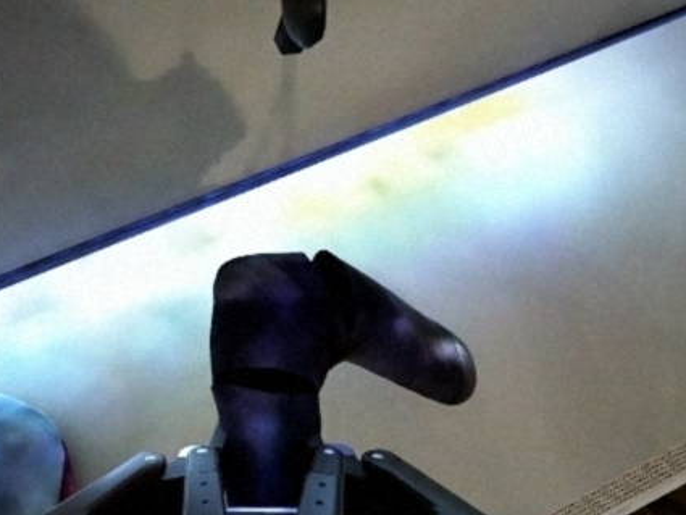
[request] how much further is the surface at (x=71, y=449) than the dark bent cylinder at pixel (x=262, y=297) from the cam
1) 0.164 m 2) 0.086 m 3) 0.045 m 4) 0.313 m
[reply] 2) 0.086 m
[request] camera to the surface at (x=383, y=128) distance pls
1) 0.774 m 2) 1.667 m 3) 0.359 m 4) 3.592 m
[reply] 3) 0.359 m
[request] How much distance separates the camera from the surface at (x=192, y=485)?
1) 0.062 m 2) 0.101 m
[reply] 2) 0.101 m
[request] What is the depth value of the surface at (x=451, y=506)?
1) 0.112 m 2) 0.061 m
[reply] 1) 0.112 m
[request] How much farther away does the surface at (x=136, y=378) sit than the surface at (x=246, y=443)?
1) 0.281 m 2) 0.509 m 3) 0.155 m
[reply] 3) 0.155 m
[request] What's the depth of the surface at (x=250, y=239) in this frame?
1) 0.621 m 2) 1.072 m 3) 0.360 m
[reply] 3) 0.360 m
